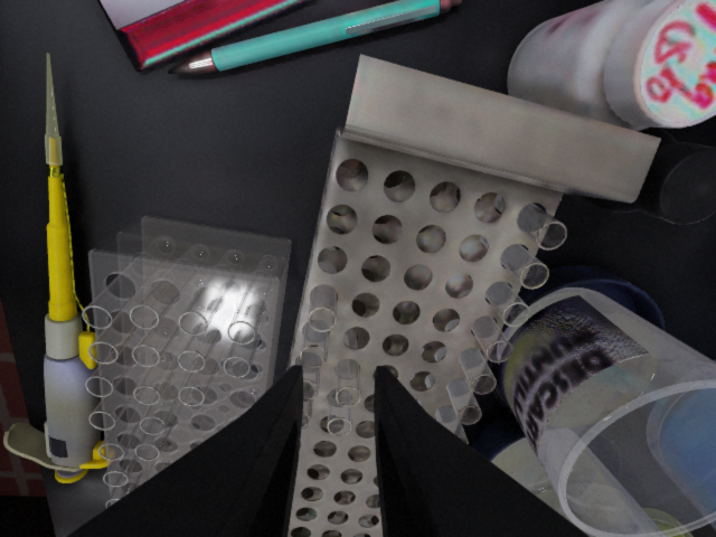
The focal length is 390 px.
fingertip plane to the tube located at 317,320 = 0.050 meters.
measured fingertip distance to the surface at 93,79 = 0.190 meters.
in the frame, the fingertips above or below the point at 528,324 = Below.
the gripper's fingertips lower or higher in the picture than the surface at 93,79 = Lower.
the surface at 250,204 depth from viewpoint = 0.217 meters.
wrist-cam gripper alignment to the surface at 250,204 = 0.052 meters to the left; 0.021 meters up.
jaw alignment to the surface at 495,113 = 0.047 meters to the right; 0.072 meters up.
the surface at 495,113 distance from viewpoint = 0.114 meters.
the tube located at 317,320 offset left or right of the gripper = 0.010 meters to the left.
